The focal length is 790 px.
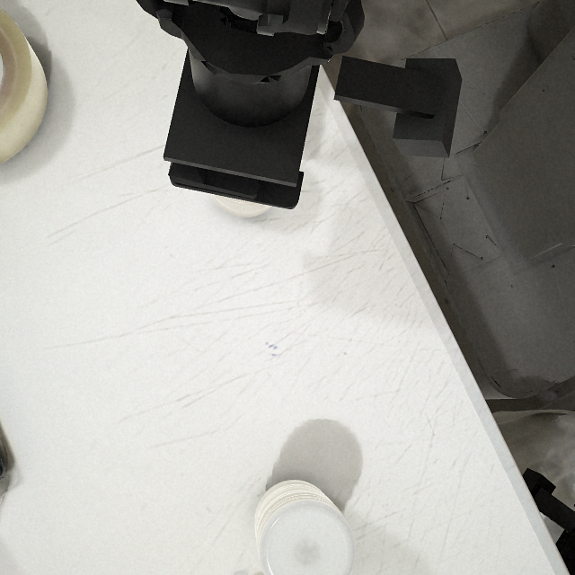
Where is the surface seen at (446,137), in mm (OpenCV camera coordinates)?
(76, -72, 380)

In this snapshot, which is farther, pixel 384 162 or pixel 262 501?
pixel 384 162

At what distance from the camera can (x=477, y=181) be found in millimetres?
1101

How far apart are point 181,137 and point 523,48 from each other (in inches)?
35.03

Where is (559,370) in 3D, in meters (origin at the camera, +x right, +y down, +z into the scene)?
(0.367, 0.112, 1.066)

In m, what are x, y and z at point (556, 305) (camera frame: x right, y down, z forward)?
(0.367, 0.025, 1.079)

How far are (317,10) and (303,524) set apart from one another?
0.899ft

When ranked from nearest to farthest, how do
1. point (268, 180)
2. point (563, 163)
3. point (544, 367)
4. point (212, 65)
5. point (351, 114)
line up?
point (212, 65)
point (268, 180)
point (563, 163)
point (544, 367)
point (351, 114)

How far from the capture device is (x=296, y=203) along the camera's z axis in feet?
1.33

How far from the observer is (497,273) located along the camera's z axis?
1.08 meters

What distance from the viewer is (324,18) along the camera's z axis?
0.26 metres

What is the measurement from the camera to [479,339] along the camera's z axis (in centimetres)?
106.6

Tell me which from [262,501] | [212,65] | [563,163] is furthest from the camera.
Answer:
[563,163]

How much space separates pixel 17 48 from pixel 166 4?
0.26 m

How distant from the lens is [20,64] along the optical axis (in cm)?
52.7

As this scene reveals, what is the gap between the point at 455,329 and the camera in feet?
3.60

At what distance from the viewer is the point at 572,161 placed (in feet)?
2.73

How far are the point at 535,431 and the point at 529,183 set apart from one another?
29.3 cm

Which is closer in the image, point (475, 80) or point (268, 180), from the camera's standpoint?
point (268, 180)

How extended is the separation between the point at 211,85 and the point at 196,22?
0.114 ft

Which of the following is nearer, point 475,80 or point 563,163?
point 563,163

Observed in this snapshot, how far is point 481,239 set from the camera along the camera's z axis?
1.09 m

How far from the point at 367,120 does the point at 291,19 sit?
862 millimetres
